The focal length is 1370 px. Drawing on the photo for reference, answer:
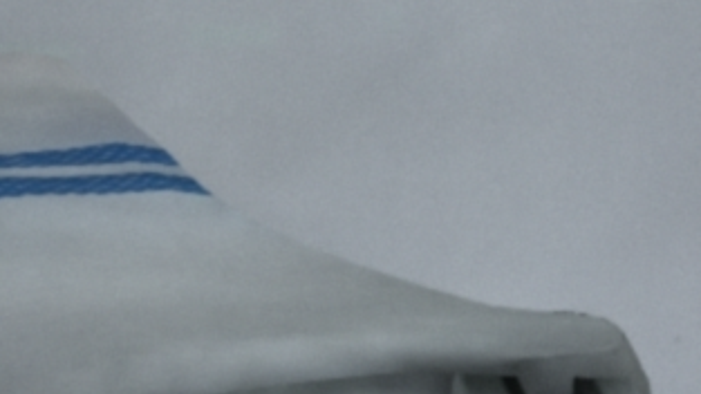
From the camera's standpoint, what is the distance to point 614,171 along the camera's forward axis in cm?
41.8

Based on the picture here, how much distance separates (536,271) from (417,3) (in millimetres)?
93

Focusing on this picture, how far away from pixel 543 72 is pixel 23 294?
10.24 inches

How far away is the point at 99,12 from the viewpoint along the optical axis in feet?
1.138

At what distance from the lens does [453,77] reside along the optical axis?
0.389 m

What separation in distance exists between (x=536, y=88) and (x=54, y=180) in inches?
8.83

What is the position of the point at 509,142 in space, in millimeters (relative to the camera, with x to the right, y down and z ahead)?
(46, -16, 402)

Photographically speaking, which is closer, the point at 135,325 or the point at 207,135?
the point at 135,325

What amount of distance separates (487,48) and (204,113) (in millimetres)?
84

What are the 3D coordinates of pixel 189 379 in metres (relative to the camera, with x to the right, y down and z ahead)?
(-0.018, 0.020, 0.151)

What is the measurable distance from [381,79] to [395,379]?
0.214m

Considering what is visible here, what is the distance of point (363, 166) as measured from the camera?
387mm

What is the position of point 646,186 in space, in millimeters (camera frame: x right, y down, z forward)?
(89, -3, 424)

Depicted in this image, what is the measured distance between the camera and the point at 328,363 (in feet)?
0.511

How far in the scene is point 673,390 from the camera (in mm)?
450

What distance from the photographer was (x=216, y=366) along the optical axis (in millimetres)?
152

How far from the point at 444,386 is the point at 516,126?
0.777 ft

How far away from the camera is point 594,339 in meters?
0.159

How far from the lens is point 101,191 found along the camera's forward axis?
0.646ft
